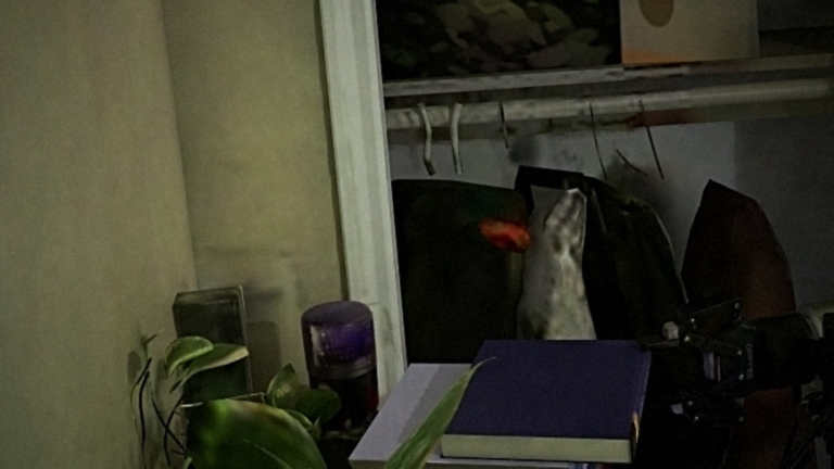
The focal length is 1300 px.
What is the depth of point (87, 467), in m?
1.009
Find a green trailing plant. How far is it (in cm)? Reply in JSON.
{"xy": [258, 430], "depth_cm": 67.7}
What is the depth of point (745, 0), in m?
2.063
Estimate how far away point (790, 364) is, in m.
1.293
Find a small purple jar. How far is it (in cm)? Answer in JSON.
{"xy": [331, 355], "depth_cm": 149.9}
